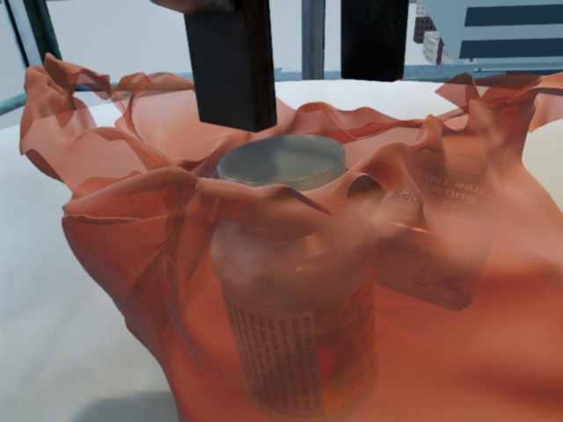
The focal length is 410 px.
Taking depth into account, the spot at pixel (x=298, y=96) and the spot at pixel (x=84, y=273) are 47.6 centimeters apart.
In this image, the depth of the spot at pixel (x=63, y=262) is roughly 26.3 centimeters.
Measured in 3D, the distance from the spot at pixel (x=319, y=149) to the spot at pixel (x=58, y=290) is 19.2 centimeters.
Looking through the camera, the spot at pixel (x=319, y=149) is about 12.6 centimeters away.
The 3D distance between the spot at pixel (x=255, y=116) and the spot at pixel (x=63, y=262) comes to 22.5 centimeters.
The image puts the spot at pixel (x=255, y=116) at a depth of 9.1 centimeters.
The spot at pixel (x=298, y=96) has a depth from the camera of 64.7 centimeters.
